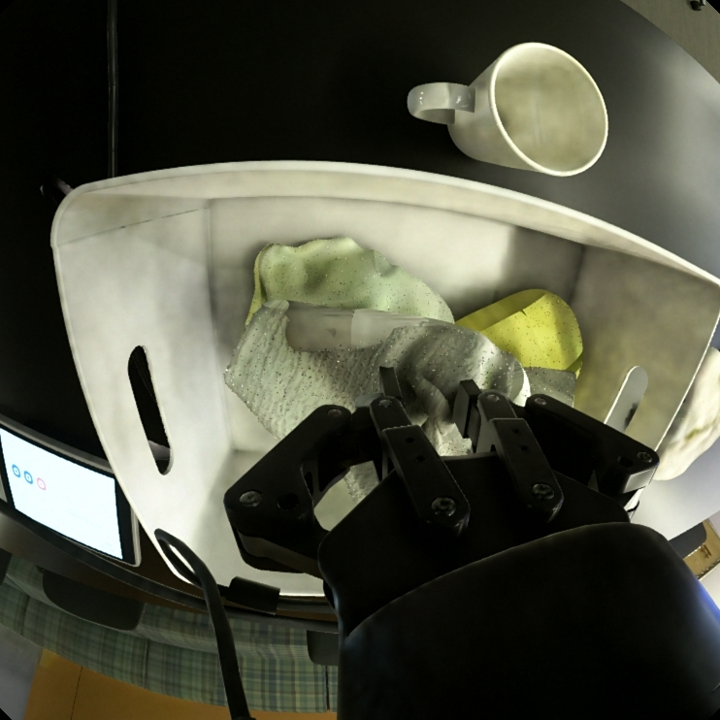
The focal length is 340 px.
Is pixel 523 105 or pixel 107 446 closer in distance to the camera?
pixel 107 446

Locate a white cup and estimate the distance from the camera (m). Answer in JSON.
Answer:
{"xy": [507, 101], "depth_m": 0.199}

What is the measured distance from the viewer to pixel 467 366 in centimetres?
14.7

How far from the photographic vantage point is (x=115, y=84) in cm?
16.0

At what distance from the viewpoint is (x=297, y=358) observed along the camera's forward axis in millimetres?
180

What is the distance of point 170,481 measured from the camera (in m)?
0.22

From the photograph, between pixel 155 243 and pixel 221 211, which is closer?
pixel 155 243

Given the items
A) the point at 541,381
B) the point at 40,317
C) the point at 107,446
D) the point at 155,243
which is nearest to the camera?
the point at 107,446

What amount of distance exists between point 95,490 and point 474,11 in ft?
2.15

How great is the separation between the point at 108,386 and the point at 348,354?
130 mm

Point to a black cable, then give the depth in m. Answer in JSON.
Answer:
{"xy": [114, 96], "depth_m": 0.166}

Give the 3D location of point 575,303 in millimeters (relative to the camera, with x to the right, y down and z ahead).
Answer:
(218, -57, 298)

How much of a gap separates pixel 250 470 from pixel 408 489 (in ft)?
0.14

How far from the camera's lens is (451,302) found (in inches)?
11.79

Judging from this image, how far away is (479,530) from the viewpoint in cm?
7.1

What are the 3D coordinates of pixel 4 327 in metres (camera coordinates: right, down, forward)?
(-0.441, -0.041, 0.262)

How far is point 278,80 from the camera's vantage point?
19.9 centimetres

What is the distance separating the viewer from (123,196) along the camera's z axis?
12.4 centimetres

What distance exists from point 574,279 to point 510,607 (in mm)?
349
